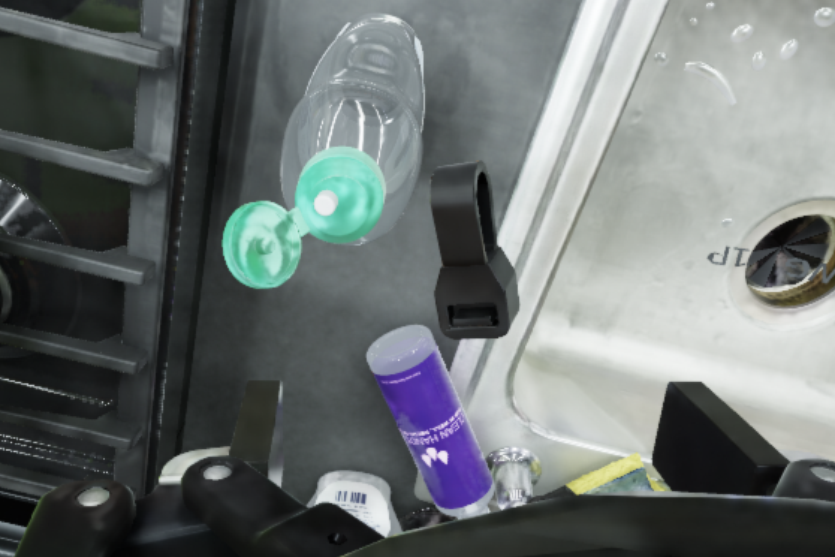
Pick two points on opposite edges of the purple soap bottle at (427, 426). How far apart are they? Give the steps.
Real size: about 4.6 cm
Edges: (404, 438), (463, 410)
Apparent size = sqrt((463 - 404)^2 + (438 - 410)^2) = 65 px
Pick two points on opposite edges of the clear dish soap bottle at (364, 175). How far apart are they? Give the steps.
Real size: about 5.2 cm
Edges: (285, 130), (409, 201)
Apparent size = sqrt((409 - 285)^2 + (201 - 130)^2) = 143 px
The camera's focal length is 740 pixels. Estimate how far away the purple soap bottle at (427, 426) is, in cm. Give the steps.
Distance from the camera = focal length * real size / apparent size = 740 * 4.6 / 65 = 52.4 cm
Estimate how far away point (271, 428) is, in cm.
13.7
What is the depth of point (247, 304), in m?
0.52
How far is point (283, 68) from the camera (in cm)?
43.4
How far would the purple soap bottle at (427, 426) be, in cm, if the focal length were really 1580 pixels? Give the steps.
Distance from the camera = focal length * real size / apparent size = 1580 * 4.6 / 65 = 111.8 cm
